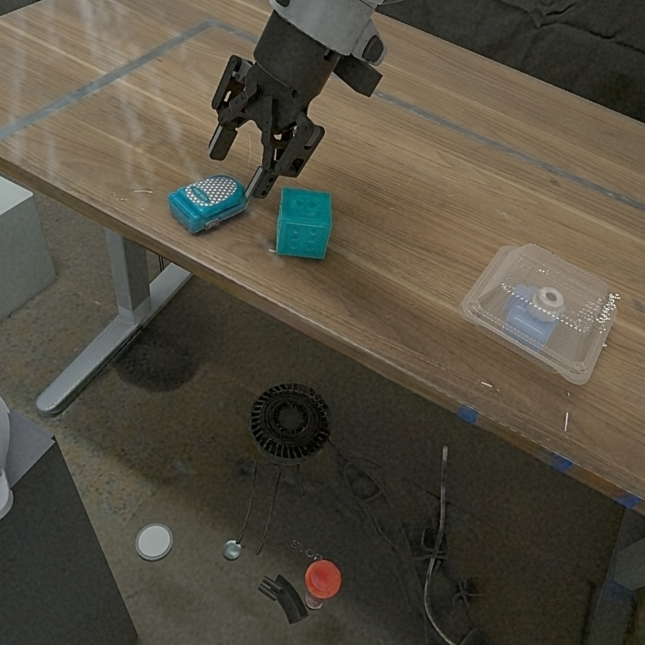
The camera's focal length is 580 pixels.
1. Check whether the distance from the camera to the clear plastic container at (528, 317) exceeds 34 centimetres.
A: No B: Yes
B
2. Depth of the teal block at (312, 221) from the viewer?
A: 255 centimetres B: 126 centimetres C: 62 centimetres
C
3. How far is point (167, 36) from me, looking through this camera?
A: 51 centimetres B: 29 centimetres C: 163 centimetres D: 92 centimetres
D
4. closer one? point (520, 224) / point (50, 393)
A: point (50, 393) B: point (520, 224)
B
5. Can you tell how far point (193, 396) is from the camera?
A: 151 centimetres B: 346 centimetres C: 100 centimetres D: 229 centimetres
A
